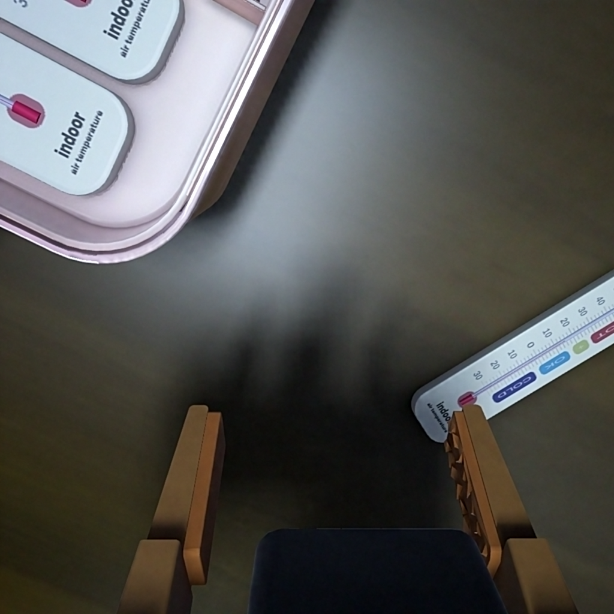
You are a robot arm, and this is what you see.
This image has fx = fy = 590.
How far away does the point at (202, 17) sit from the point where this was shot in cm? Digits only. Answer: 16.3
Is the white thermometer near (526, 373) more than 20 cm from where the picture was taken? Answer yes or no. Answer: yes
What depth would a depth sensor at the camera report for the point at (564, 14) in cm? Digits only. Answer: 27.0
